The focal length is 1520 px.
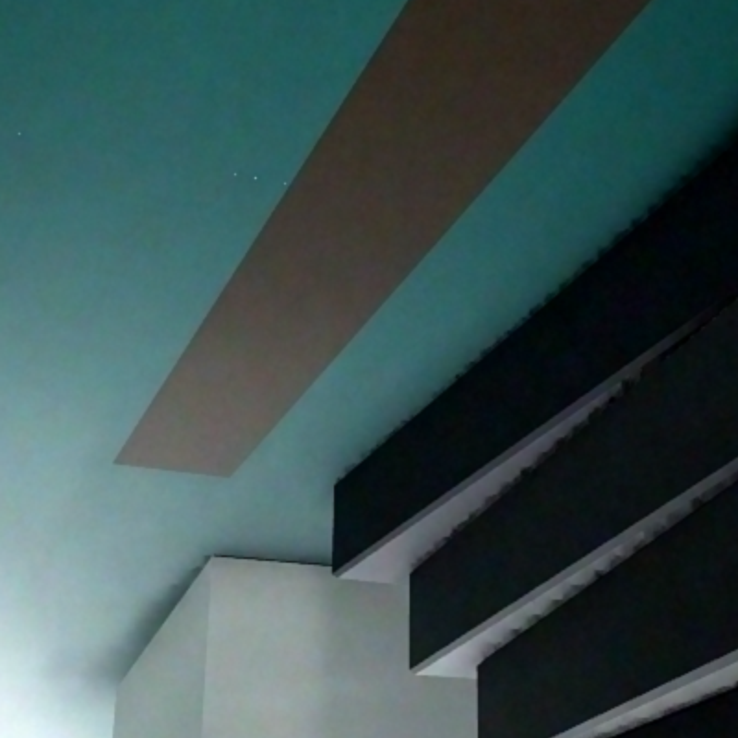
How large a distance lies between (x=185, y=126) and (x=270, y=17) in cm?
4.2

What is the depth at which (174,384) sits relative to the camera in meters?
0.434

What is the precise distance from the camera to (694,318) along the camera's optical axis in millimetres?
308

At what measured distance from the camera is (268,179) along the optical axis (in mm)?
324

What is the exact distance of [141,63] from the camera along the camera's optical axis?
0.931 ft

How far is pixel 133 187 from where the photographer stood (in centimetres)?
32.8

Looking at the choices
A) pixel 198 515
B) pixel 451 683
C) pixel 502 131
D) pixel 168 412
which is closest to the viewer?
pixel 502 131

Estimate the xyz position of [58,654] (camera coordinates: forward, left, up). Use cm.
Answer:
(78.4, 15.8, -14.5)

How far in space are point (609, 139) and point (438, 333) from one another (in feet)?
0.342

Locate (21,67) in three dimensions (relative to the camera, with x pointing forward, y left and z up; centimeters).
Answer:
(28.6, 6.6, 5.7)

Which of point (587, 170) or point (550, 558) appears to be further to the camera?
point (550, 558)

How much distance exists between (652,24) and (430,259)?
10.2 cm

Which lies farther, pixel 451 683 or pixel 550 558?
pixel 451 683

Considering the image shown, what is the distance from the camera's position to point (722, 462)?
11.44 inches

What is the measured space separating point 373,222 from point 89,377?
0.413 ft

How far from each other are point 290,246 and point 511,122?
0.239 ft

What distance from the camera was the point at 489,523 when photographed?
41.7 centimetres

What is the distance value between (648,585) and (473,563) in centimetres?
10.4

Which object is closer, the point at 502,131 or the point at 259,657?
the point at 502,131

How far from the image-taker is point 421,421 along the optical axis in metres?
0.445

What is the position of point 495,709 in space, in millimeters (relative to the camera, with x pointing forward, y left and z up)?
(430, -36, -96)

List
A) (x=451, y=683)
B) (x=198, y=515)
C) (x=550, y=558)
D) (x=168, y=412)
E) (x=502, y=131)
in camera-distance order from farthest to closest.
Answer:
1. (x=451, y=683)
2. (x=198, y=515)
3. (x=168, y=412)
4. (x=550, y=558)
5. (x=502, y=131)

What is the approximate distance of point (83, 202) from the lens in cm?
33.5
